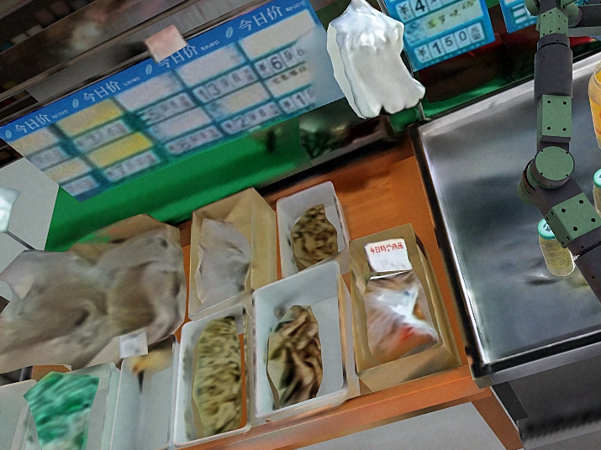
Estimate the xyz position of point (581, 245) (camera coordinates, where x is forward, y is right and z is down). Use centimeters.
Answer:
(94.2, 43.4, 3.2)

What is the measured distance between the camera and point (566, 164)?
3.125 feet

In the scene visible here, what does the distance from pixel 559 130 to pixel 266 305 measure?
101.7cm

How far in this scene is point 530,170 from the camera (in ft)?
3.23

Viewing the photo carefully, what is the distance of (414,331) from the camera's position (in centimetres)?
140.5

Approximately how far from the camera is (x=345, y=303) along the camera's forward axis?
163.7 cm

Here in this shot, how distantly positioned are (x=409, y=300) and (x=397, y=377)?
18.5 centimetres

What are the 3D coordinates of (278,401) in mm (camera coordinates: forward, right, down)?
(1574, -55, 451)

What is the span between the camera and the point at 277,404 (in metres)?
1.58

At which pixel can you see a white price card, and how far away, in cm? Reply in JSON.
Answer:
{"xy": [378, 259], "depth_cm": 156.7}

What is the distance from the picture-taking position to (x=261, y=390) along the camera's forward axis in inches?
61.61

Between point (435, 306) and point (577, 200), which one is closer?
point (577, 200)

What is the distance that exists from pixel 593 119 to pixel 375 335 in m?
0.73

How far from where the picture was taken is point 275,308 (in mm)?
1787

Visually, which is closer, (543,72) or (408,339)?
(543,72)

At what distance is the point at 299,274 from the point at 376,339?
312 mm

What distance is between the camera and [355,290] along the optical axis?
1.60 meters

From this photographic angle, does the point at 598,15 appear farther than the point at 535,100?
Yes
